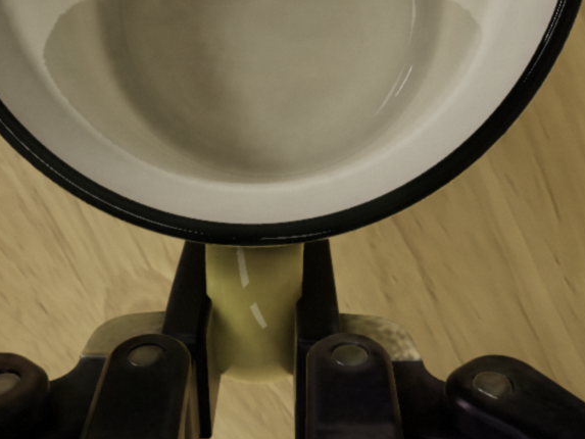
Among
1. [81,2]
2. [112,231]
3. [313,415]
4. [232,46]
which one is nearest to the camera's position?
[313,415]

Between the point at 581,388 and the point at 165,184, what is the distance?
0.684ft

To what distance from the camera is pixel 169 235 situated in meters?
0.105

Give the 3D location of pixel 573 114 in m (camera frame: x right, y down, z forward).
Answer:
(0.096, -0.036, 0.250)

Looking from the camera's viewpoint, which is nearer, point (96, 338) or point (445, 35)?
point (96, 338)

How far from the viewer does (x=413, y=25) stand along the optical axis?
0.583 feet

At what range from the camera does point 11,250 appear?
25.9 centimetres

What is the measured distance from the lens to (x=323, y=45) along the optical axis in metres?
0.178

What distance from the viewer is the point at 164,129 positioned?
17.8 cm

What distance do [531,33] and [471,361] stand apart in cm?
4.7

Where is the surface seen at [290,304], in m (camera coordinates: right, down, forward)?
(0.000, 0.014, 0.119)

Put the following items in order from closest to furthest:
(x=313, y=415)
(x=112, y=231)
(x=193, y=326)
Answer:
(x=313, y=415) < (x=193, y=326) < (x=112, y=231)

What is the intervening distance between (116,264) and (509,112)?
0.185 m

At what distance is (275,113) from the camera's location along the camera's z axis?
0.180m

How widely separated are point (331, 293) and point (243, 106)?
0.074 metres

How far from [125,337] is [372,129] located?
0.088 meters

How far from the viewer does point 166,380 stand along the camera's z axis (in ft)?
0.316

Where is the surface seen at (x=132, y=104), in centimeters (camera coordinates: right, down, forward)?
(-3.8, -2.7, 17.4)

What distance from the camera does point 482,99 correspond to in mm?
107

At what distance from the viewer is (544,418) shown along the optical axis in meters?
0.090

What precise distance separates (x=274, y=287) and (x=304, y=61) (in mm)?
79

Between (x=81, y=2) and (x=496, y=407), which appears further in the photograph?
(x=81, y=2)

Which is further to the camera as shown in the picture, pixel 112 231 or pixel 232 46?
pixel 112 231
